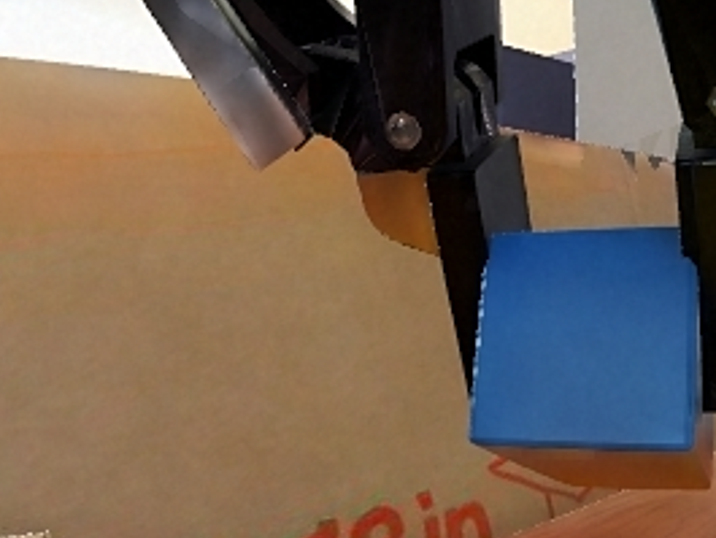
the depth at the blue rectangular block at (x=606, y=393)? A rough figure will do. 9 cm
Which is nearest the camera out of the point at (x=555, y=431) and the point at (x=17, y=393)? the point at (x=555, y=431)
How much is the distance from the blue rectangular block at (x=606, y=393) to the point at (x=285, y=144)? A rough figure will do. 5 cm
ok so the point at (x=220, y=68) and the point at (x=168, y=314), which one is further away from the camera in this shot the point at (x=168, y=314)
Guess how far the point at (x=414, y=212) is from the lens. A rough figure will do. 11 cm
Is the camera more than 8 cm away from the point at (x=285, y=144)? yes
